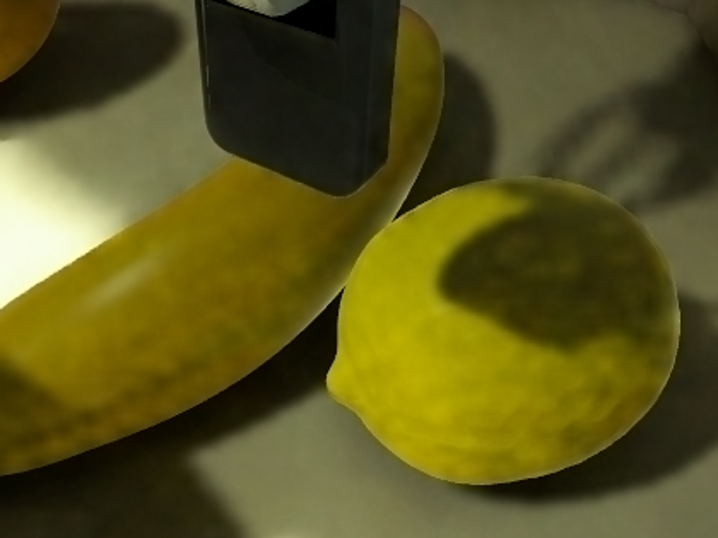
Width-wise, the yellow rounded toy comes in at 5.7 cm.
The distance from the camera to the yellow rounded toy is 16.2 cm.
